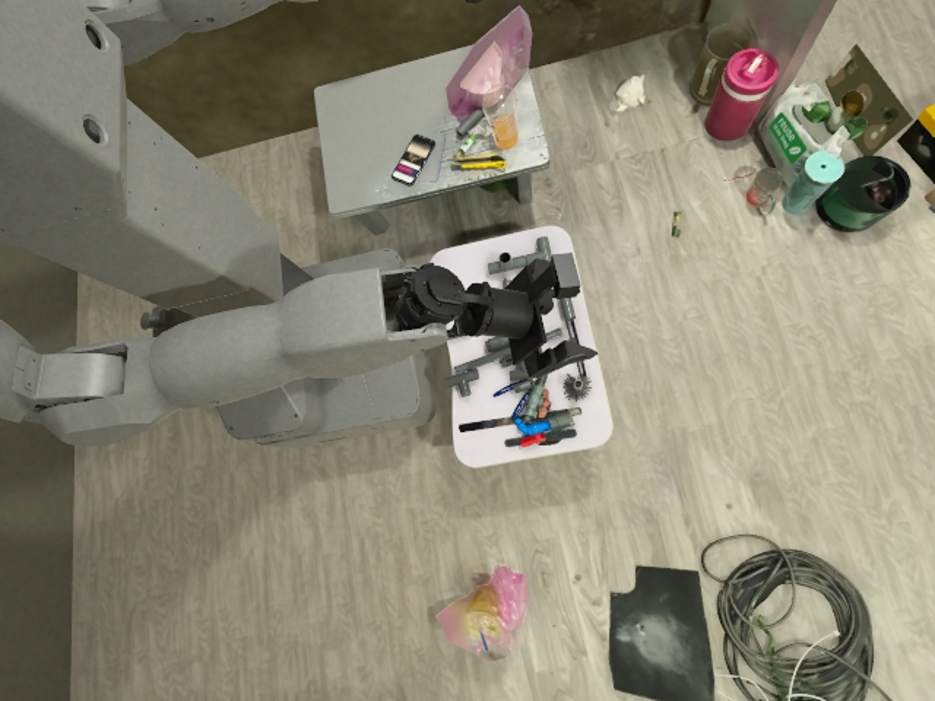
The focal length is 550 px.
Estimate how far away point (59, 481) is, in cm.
183.8
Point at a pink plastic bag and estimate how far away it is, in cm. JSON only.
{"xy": [487, 638], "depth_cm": 142.4}
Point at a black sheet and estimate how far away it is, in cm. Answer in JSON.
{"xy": [645, 630], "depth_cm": 146.9}
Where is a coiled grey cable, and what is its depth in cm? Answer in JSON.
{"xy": [826, 675], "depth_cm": 136.6}
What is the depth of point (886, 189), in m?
1.541
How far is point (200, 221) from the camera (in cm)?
83.2
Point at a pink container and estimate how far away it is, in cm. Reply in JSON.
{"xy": [739, 100], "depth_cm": 155.3}
